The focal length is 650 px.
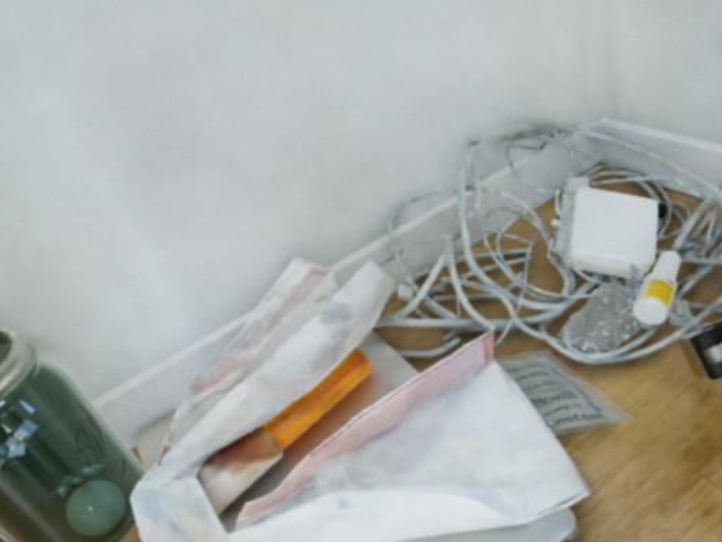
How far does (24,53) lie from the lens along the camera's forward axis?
444 mm

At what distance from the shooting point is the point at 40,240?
1.604 feet

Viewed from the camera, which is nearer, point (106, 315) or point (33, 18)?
point (33, 18)

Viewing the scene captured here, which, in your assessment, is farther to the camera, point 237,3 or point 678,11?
point 678,11

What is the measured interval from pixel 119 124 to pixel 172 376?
212mm

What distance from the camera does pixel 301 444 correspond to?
0.488 m

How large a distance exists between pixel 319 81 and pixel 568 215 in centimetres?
23.9

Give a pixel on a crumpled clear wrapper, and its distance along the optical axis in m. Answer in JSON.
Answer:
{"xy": [606, 312], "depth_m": 0.503}

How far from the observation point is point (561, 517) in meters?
0.372

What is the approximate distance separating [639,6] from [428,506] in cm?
48.7

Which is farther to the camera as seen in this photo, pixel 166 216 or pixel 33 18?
pixel 166 216

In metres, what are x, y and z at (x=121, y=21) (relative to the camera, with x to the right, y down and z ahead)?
(-0.162, -0.169, 0.462)

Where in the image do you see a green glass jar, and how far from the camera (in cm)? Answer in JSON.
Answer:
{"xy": [56, 451], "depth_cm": 43.4}

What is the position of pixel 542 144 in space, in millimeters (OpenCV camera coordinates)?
(192, -133, 680)

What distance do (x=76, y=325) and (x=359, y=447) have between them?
25.5 centimetres

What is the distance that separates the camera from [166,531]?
44.1cm

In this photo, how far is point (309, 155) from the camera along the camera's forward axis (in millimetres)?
562

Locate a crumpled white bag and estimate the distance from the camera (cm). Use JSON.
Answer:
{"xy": [373, 480], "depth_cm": 40.2}

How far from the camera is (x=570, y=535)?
1.198 ft

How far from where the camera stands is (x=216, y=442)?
464 millimetres
